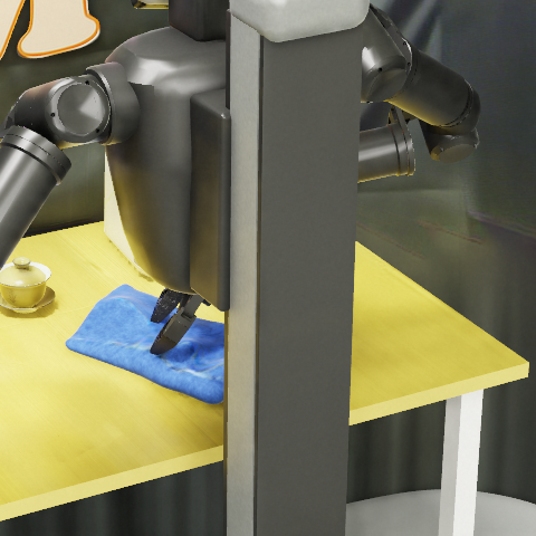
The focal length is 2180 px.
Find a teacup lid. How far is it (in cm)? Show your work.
Pixel: (22, 270)
Endpoints: (2, 271), (41, 271)
Size in the image = 41 − 2 = 39 px
Actual size ≈ 6.3 cm
Depth = focal length × actual size ÷ size in the image = 2180 × 6.3 ÷ 39 = 352.2 cm
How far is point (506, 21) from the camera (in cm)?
390.7
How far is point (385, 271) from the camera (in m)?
3.643
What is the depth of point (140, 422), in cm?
318.4
